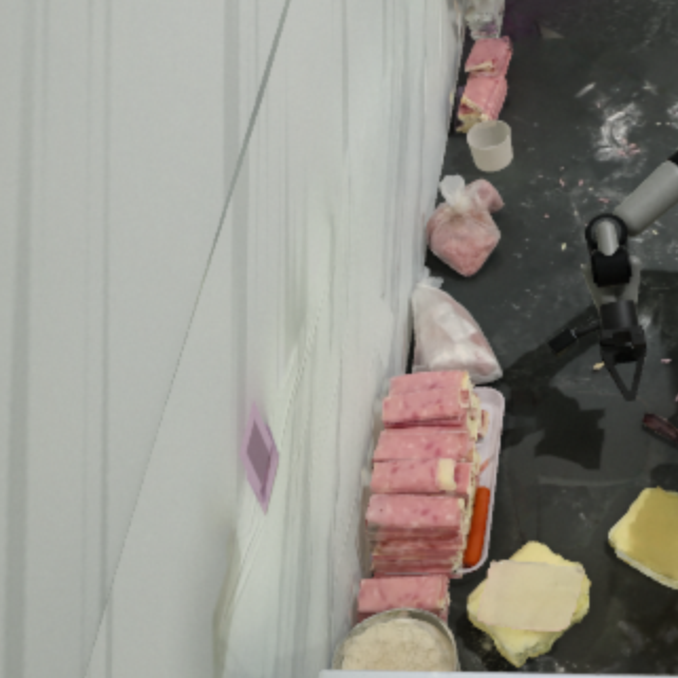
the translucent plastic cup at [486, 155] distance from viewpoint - 2.78 metres.
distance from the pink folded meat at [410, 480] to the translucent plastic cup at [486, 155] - 0.83 metres.
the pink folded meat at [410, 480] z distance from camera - 2.18 metres.
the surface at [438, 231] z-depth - 2.64 metres.
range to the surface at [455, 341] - 2.45 metres.
